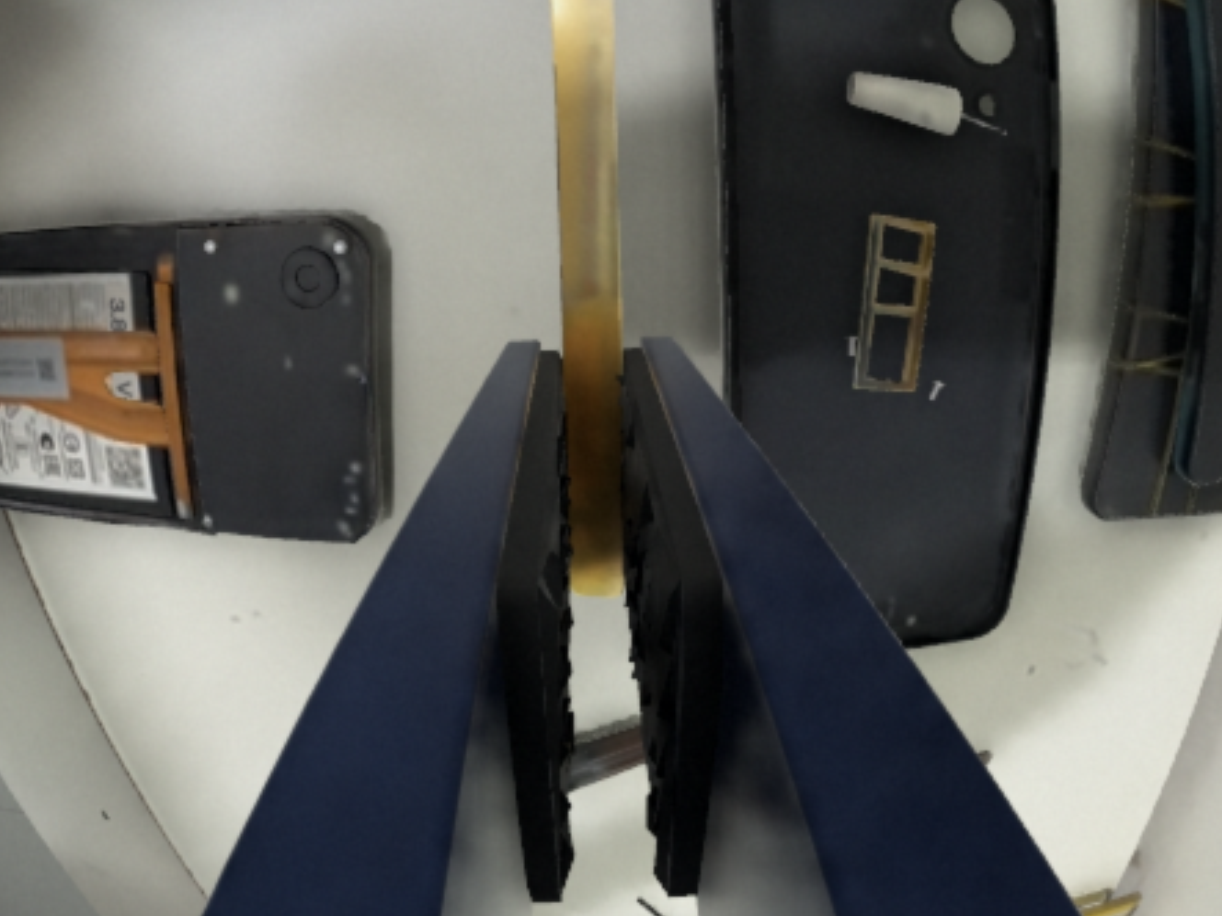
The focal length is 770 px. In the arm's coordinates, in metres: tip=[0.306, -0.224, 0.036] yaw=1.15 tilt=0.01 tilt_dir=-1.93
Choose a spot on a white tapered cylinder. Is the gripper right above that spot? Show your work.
White tapered cylinder: pixel (903, 103)
Going straight down, the gripper lands at: (589, 322)
Offset right in the picture ≈ 0.063 m
Offset up in the picture ≈ 0.047 m
Picture right, in the arm's axes = (cos(yaw), sin(yaw)) = (cos(1.15), sin(1.15)) = (0.408, 0.913)
Picture up, in the arm's axes = (-sin(yaw), cos(yaw)) = (-0.913, 0.408)
Move = offset right · picture right + offset up · picture up = 0.063 · (0.408, 0.913) + 0.047 · (-0.913, 0.408) = (-0.017, 0.077) m
Target = tip + move = (0.306, -0.224) + (-0.017, 0.077) = (0.289, -0.147) m
Distance to move = √((-0.017)² + 0.077²) = 0.079 m
Lined up (within 0.02 m)? 0.079 ≥ 0.02, so no
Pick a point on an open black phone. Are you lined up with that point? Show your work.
Open black phone: pixel (84, 371)
Going straight down, the gripper lands at: (589, 322)
Offset right in the picture ≈ -0.117 m
Offset up in the picture ≈ -0.002 m
Picture right, in the arm's axes = (cos(yaw), sin(yaw)) = (cos(1.15), sin(1.15)) = (0.408, 0.913)
Picture up, in the arm's axes = (-sin(yaw), cos(yaw)) = (-0.913, 0.408)
Move = offset right · picture right + offset up · picture up = -0.117 · (0.408, 0.913) + (-0.002) · (-0.913, 0.408) = (-0.046, -0.108) m
Target = tip + move = (0.306, -0.224) + (-0.046, -0.108) = (0.260, -0.332) m
Distance to move = √((-0.046)² + (-0.108)²) = 0.117 m
Lined up (within 0.02 m)? 0.117 ≥ 0.02, so no
